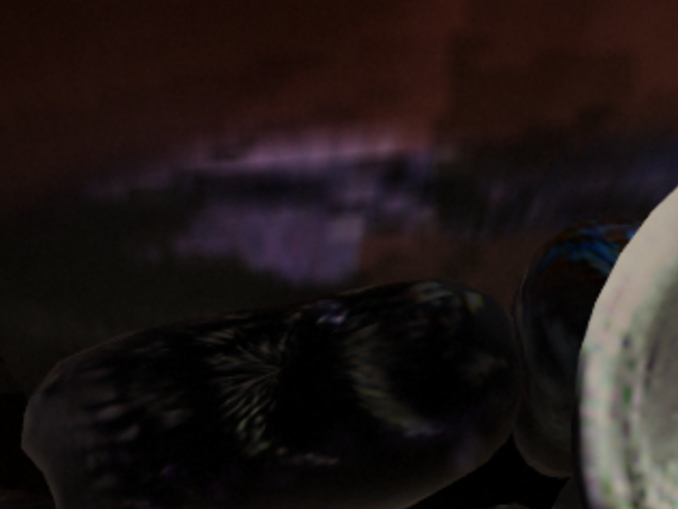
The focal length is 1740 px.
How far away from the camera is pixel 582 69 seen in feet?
1.84

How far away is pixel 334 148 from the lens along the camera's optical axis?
600mm

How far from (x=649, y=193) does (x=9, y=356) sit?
30.4cm

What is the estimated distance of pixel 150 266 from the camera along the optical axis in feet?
2.29

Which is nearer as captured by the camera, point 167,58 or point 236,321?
point 167,58

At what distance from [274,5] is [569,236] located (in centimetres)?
13.2

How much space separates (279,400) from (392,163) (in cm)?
11.9

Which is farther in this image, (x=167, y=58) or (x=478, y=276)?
(x=478, y=276)

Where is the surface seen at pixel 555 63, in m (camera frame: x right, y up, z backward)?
(0.068, 0.061, -0.552)

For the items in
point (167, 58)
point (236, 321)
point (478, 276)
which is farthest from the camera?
point (478, 276)

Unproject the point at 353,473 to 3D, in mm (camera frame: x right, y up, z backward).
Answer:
(5, -72, -567)

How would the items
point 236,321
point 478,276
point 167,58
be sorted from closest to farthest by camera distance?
point 167,58
point 236,321
point 478,276

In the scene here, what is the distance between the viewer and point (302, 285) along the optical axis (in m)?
0.74

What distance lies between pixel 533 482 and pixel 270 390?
0.653 feet

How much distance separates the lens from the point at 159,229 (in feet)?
2.16

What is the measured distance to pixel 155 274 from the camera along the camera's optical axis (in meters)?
0.71

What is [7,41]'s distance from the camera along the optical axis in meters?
0.49

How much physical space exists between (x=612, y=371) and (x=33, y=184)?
245 millimetres

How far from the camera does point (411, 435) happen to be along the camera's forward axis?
1.833 feet

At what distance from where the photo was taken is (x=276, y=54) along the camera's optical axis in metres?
0.52

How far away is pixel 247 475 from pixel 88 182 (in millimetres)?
126

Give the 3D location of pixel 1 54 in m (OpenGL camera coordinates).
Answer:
(-0.097, 0.058, -0.502)
